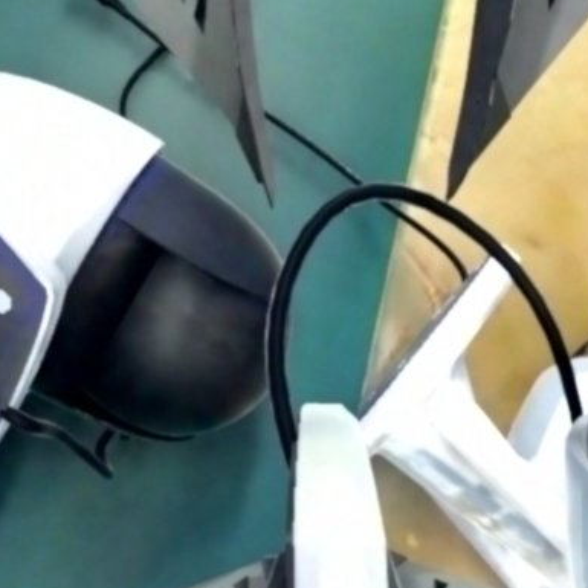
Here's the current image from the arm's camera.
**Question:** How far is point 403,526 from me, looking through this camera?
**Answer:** 28.8 cm from the camera.

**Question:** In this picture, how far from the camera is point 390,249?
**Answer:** Somewhere near 35.6 cm.

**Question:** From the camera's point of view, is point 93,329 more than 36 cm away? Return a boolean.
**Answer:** False

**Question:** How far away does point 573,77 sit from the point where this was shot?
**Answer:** About 43.7 cm.

